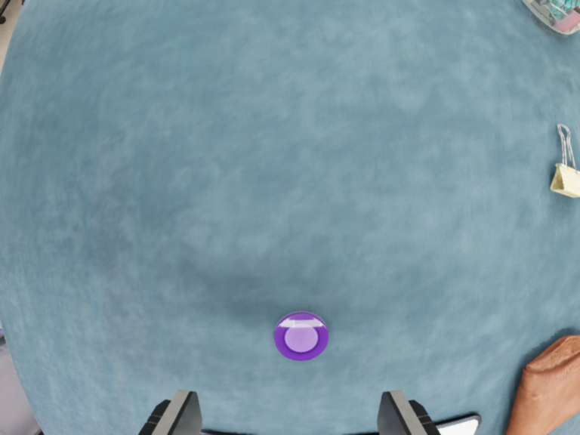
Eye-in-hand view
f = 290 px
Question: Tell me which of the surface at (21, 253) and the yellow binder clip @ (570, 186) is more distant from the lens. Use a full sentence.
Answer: Out of the surface at (21, 253) and the yellow binder clip @ (570, 186), the one further from the camera is the surface at (21, 253).

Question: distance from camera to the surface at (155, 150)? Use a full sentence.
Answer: In this image, the depth of the surface at (155, 150) is roughly 14.9 cm.

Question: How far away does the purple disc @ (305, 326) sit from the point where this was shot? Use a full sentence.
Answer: Looking through the camera, the purple disc @ (305, 326) is about 14.6 cm away.

